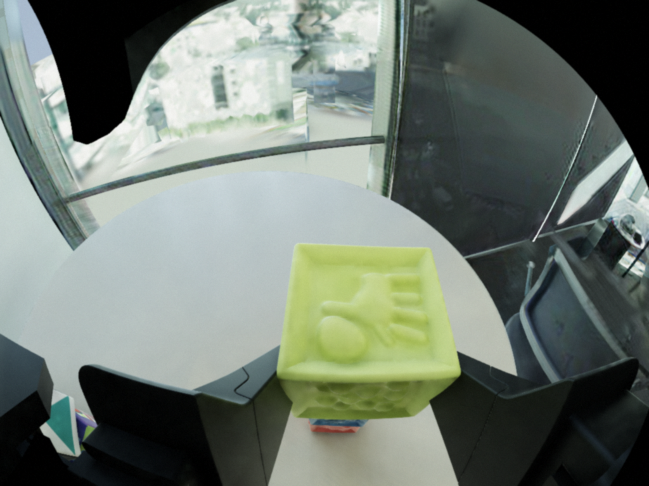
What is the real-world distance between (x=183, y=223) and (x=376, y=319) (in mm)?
572

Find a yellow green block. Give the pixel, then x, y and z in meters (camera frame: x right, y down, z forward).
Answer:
(398, 345), at (0.023, 0.031, 0.083)

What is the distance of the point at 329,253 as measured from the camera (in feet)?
0.35

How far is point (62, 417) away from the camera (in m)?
0.17

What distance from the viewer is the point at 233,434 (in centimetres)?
4.6

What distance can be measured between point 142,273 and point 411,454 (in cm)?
51.9

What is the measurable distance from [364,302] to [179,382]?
0.36 metres

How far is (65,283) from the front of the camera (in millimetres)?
436

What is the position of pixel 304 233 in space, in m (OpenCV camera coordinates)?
(-0.037, -0.018, 0.532)

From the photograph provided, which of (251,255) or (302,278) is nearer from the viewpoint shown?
(302,278)

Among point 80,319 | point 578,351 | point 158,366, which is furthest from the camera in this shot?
point 578,351

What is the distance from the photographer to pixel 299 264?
0.333 ft

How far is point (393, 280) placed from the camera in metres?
0.10

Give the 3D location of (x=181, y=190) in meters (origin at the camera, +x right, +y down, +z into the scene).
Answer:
(-0.355, -0.130, 0.648)

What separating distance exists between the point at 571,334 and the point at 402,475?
65.2 cm

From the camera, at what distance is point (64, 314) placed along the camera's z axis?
1.259 feet

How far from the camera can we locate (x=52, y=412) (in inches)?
6.46

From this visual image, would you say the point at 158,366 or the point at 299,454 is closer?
the point at 299,454
